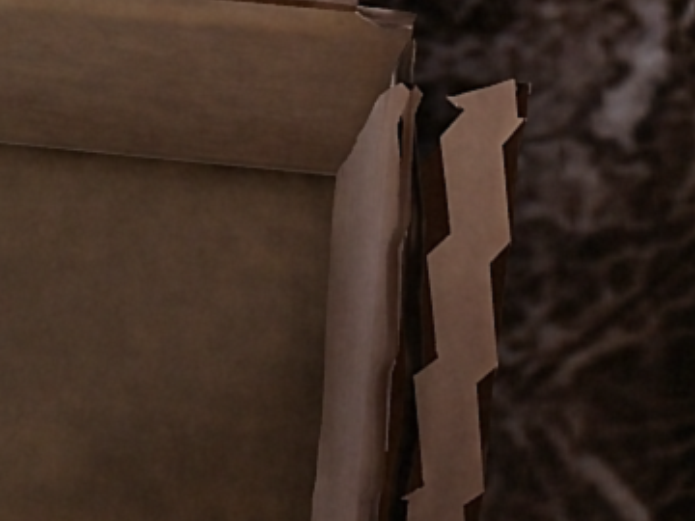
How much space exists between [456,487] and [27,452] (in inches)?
2.44

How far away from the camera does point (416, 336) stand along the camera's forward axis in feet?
0.288

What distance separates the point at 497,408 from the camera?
0.138 metres

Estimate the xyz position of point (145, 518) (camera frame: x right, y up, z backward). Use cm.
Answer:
(-1.9, -2.4, -13.5)

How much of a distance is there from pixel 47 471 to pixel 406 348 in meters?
0.059

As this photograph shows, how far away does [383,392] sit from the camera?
0.291 feet

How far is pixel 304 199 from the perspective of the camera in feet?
0.451

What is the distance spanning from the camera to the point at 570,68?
141 mm

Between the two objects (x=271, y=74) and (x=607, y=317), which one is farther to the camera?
(x=607, y=317)

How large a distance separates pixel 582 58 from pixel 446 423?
0.215 ft

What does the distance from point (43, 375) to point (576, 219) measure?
2.13 inches

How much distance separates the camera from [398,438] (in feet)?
0.288

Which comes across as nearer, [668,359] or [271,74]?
[271,74]

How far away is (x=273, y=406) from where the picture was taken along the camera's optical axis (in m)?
0.136

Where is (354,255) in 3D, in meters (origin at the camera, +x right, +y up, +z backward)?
(0.001, 0.000, -0.105)

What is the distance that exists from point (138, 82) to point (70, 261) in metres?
0.034

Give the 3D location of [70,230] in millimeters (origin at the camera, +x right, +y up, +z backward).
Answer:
(-27, 3, -137)

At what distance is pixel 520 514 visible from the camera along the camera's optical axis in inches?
5.41

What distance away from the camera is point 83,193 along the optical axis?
0.137m
